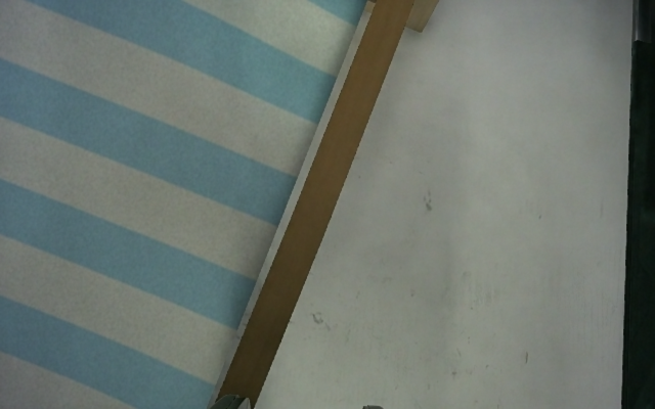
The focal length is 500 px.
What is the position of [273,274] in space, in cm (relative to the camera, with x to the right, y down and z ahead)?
(-1.6, 2.1, 15.3)

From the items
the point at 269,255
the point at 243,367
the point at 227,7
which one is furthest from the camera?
the point at 269,255

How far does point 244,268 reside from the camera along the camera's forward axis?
17.9cm

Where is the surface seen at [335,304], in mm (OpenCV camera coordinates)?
(4, 56, 282)

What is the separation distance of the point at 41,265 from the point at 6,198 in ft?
0.089

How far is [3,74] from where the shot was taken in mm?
177

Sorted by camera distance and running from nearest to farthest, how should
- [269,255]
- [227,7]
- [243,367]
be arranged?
1. [243,367]
2. [227,7]
3. [269,255]

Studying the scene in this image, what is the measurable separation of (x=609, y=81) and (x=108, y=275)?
0.292 meters

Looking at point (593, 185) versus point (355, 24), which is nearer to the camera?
point (355, 24)

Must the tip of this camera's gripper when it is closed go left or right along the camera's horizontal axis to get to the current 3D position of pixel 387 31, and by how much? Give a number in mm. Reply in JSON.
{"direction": "right", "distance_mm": 24}

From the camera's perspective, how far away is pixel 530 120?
0.968 ft

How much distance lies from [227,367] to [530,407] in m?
0.172

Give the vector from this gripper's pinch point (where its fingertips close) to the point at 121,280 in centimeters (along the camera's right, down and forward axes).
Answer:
(-7.0, -2.3, 4.9)

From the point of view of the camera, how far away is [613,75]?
0.299 meters

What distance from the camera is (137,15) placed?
6.84 inches

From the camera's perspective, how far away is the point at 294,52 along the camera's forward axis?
7.08 inches

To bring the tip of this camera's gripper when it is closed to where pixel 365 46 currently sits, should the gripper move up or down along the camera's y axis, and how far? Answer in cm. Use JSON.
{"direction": "up", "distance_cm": 10.2}

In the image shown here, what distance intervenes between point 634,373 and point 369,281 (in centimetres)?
15.8

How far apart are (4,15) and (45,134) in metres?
0.042

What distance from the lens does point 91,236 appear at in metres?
0.183

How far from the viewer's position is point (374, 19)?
16.1cm

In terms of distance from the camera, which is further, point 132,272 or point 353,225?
point 353,225

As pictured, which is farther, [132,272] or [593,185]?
[593,185]

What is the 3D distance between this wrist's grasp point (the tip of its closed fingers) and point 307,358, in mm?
151

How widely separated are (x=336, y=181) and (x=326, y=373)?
0.525 feet

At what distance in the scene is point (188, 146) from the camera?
0.591ft

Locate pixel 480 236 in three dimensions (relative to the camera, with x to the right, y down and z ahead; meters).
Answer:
(0.088, 0.019, 0.289)
